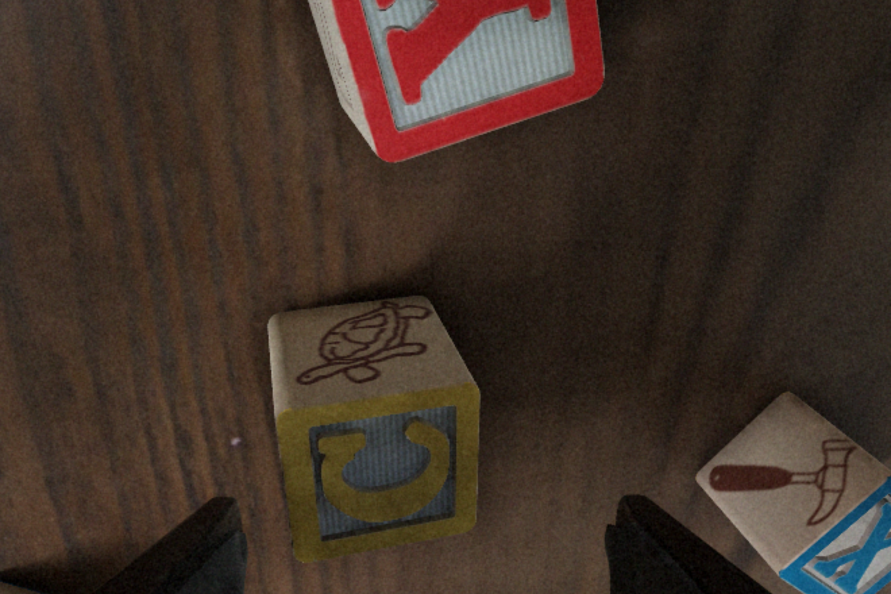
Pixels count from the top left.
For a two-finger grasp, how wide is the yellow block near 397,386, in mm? 30 millimetres
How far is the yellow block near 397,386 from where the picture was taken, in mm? 97 millimetres
